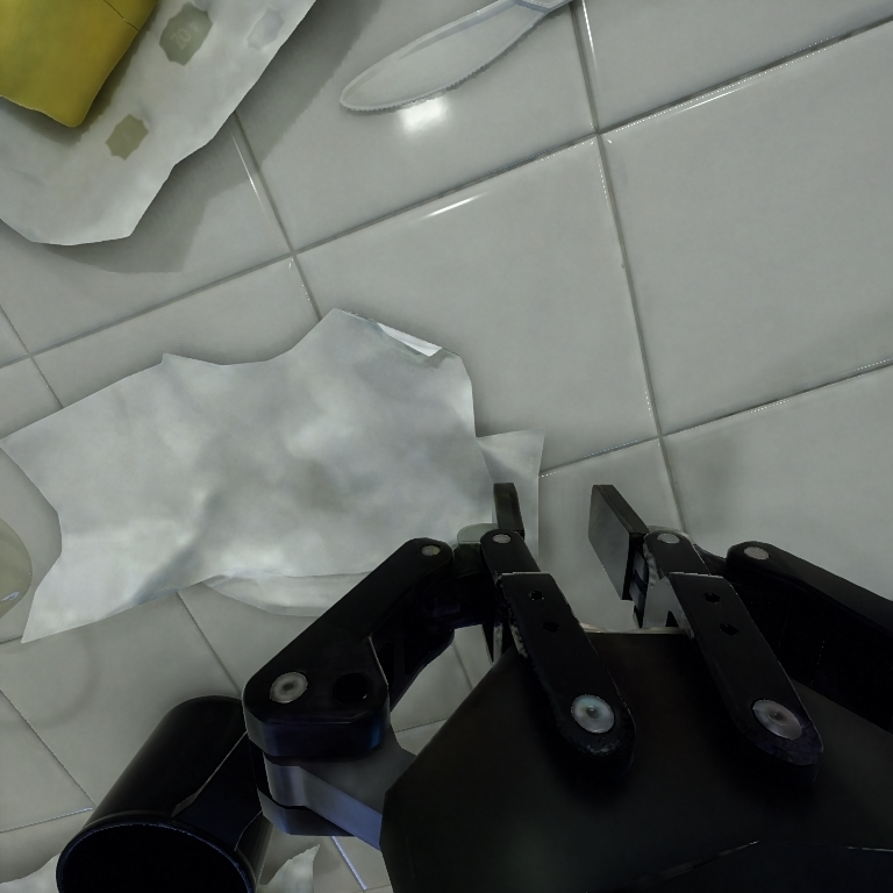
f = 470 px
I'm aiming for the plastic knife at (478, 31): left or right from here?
Confirmed: left.
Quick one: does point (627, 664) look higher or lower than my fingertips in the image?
Point (627, 664) is lower in the image.
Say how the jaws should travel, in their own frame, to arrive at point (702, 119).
You'd move 4.6 cm to the right, 12.7 cm up and 2.9 cm forward.
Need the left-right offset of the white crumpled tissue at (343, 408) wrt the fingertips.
7.6 cm to the left, approximately.
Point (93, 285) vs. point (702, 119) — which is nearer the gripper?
Point (702, 119) is nearer.
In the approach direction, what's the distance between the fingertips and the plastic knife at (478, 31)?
Estimated 2.5 cm.
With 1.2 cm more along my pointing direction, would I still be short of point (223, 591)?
yes
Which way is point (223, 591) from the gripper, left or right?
Left for point (223, 591).
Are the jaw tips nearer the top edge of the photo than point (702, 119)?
No.
